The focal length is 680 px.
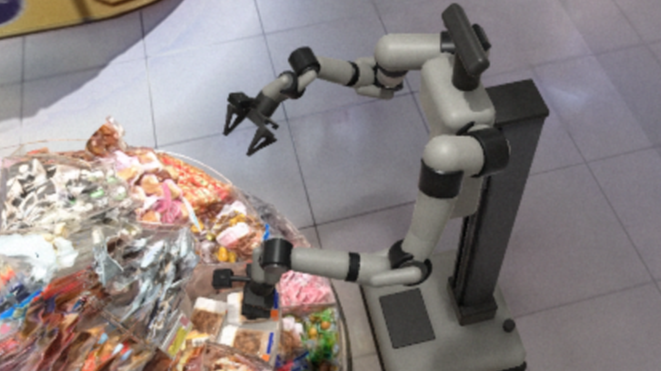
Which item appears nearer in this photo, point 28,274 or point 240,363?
point 28,274

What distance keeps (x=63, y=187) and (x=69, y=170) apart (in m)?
0.045

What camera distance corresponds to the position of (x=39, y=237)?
1.269m

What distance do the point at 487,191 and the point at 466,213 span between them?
0.269 feet

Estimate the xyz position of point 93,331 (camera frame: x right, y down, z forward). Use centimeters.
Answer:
(-44.0, 27.2, 127.5)

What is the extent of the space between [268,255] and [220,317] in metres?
0.322

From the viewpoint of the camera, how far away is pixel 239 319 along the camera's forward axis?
1639mm

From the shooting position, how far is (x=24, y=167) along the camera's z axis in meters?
1.477

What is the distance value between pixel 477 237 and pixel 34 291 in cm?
115.3

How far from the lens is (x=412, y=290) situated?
237.4cm

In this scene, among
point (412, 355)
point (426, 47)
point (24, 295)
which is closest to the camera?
point (24, 295)

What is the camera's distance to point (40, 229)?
4.410 feet

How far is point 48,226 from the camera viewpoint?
4.430 feet

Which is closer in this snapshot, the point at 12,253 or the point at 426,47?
the point at 12,253

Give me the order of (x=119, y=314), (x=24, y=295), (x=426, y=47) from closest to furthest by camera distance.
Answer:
(x=24, y=295), (x=119, y=314), (x=426, y=47)

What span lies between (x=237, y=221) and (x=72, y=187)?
373 mm

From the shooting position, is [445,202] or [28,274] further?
[445,202]

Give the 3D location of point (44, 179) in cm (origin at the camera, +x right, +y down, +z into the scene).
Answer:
(-60.8, -1.2, 147.0)

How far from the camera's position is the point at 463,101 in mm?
1389

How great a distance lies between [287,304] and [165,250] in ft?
1.817

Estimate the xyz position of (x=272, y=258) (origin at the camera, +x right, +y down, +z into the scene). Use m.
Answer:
(-0.117, 0.148, 1.383)

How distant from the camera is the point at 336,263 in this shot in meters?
1.413

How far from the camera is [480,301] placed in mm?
2222
